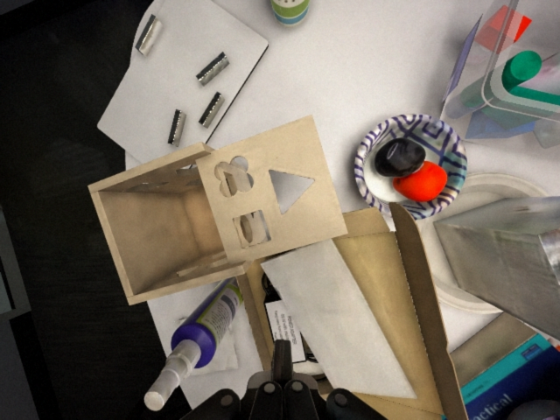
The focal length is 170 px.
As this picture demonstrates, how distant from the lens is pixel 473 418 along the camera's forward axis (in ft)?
0.85

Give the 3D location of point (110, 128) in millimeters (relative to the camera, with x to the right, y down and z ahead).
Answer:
(-324, -157, 330)

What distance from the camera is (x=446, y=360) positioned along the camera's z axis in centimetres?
18.2

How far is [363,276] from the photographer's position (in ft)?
0.77

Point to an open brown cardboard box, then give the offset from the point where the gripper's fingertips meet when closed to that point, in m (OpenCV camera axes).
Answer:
(370, 228), offset (0.113, -0.078, 0.097)

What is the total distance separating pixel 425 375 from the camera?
0.726 ft

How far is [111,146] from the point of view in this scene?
1.18 m

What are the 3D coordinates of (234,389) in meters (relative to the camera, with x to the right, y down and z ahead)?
(-0.090, 0.359, 0.345)

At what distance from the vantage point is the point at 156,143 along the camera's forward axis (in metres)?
0.32

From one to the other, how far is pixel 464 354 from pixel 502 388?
0.148 feet

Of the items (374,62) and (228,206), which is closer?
(228,206)

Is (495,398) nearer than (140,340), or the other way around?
(495,398)

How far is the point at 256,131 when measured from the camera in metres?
0.31

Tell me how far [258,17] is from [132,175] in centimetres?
33.6

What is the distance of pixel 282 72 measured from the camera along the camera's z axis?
29.7cm

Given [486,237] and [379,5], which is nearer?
[486,237]

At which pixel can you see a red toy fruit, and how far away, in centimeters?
[423, 178], 23.4 centimeters

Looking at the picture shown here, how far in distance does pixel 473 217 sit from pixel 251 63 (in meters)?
0.42

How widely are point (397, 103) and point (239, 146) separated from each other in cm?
27.7

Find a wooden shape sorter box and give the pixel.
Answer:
(196, 221)
